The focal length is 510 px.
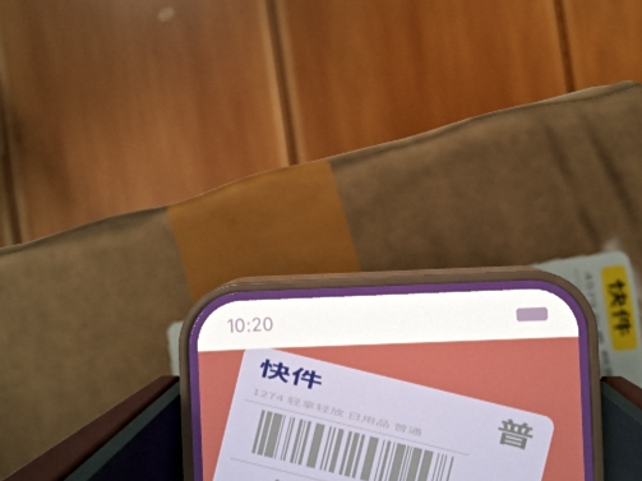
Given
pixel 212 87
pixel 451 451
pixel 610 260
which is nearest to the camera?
pixel 451 451

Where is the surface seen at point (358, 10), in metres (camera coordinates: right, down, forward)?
(0.020, -0.122, 0.261)

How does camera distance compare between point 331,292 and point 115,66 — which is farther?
point 115,66

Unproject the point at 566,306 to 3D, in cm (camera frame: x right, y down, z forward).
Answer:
(4.5, 1.2, 9.0)

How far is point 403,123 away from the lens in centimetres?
26.1

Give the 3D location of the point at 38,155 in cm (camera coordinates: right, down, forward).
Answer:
(-14.8, -4.6, 28.4)

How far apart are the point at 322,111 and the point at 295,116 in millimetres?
14

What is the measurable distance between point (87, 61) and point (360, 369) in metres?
0.254

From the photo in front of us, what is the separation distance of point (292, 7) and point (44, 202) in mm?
168

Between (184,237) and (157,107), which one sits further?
(157,107)

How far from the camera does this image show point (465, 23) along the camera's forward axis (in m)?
0.255

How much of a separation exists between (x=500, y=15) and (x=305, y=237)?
19.3 centimetres

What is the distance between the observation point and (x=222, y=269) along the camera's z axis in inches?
5.48

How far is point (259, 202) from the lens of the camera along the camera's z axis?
0.136 metres

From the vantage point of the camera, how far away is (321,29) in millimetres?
263

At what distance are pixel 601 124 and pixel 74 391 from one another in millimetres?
157

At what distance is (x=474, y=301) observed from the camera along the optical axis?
0.303ft

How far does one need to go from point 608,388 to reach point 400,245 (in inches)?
2.32

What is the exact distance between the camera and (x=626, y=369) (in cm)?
12.9

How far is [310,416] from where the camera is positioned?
0.319 ft

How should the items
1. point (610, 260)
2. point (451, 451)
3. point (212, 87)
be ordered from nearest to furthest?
point (451, 451)
point (610, 260)
point (212, 87)

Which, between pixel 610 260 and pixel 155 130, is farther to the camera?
pixel 155 130

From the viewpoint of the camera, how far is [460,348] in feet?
0.306
